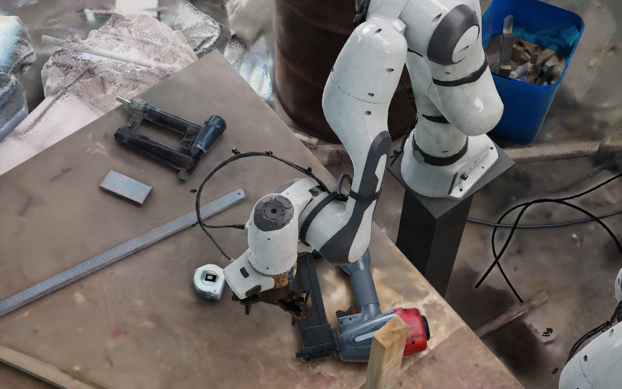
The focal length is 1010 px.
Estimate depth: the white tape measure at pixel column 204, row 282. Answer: 6.8 feet
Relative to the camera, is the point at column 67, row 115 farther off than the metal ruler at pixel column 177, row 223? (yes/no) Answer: Yes
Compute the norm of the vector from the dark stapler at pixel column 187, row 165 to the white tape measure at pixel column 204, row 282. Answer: 1.0 feet
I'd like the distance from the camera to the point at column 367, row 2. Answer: 5.4 feet
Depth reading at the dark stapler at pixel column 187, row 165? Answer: 7.3 feet
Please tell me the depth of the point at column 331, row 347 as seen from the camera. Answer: 6.6 feet
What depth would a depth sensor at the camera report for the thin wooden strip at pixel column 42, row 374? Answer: 6.5 feet
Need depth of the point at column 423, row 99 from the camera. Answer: 6.6 feet
